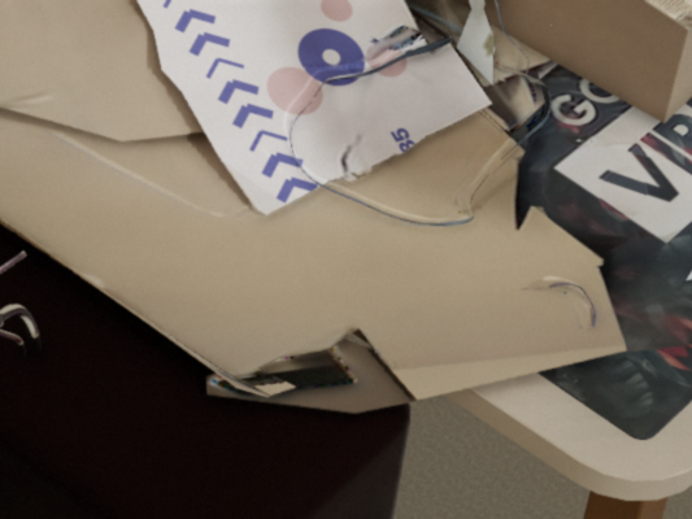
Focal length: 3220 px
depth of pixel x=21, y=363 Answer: about 8.0 feet
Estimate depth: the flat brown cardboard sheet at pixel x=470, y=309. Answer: about 8.2 feet
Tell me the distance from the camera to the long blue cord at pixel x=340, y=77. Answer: about 8.6 feet
